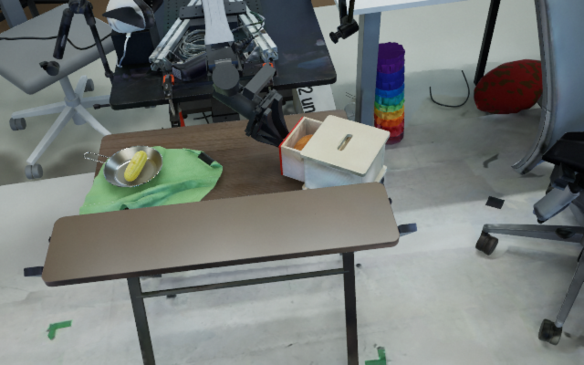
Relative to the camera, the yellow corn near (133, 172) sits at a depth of 1.27 m.
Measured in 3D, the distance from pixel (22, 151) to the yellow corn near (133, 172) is 1.48 m.
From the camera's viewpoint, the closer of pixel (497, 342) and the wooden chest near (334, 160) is the wooden chest near (334, 160).
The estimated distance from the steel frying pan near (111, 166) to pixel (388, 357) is 1.00 m.
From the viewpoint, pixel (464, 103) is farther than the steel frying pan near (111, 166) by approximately 1.22 m.
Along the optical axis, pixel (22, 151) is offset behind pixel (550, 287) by 0.64 m.
